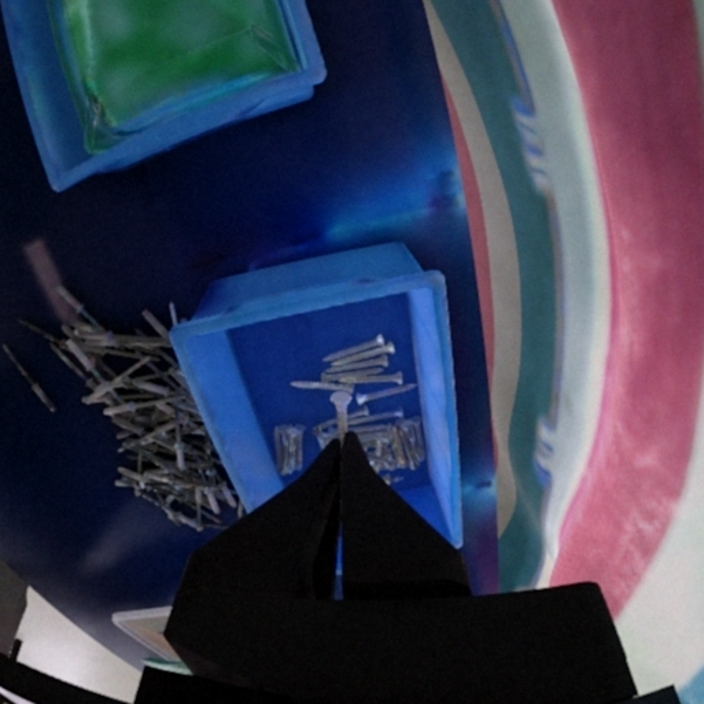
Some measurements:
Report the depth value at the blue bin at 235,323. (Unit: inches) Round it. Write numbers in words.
six inches
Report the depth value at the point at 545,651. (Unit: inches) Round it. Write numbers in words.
two inches
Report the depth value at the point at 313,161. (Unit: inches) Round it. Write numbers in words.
six inches
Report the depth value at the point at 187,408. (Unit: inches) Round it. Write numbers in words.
eight inches
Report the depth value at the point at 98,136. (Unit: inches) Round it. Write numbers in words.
five inches
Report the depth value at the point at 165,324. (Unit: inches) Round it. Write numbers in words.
eight inches
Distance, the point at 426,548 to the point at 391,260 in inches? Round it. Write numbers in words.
five inches
